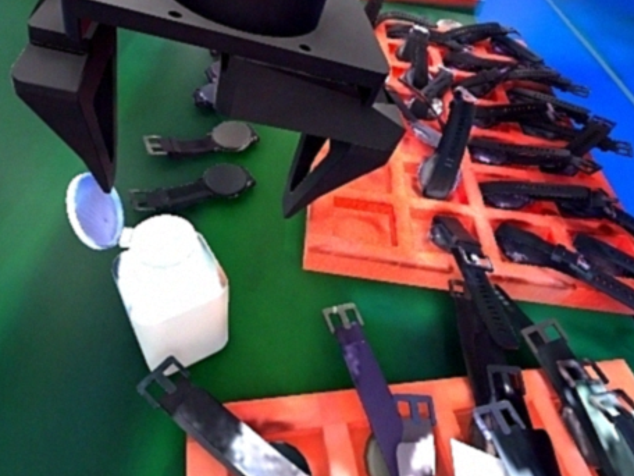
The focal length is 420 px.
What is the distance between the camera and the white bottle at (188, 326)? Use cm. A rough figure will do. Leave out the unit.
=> 26
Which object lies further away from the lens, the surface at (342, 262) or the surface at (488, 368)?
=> surface at (342, 262)
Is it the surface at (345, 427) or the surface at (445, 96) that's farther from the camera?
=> surface at (445, 96)
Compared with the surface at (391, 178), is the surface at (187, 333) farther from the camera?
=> nope
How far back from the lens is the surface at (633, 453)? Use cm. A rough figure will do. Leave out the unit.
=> 27
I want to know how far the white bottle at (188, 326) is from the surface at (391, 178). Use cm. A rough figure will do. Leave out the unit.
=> 26
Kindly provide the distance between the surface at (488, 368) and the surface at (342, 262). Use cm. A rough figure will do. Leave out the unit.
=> 14
